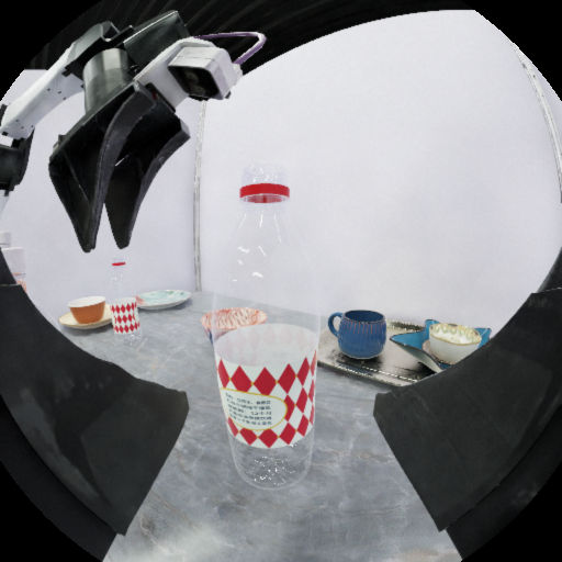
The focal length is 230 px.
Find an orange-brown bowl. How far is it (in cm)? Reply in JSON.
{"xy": [85, 313], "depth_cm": 41.5}
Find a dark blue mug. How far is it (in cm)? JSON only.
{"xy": [369, 337], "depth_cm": 32.0}
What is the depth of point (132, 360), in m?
0.317
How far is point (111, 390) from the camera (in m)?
0.042
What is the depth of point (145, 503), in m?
0.093
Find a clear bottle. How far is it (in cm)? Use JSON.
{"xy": [270, 327], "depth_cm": 10.2}
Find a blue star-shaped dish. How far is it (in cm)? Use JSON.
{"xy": [409, 340], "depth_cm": 32.5}
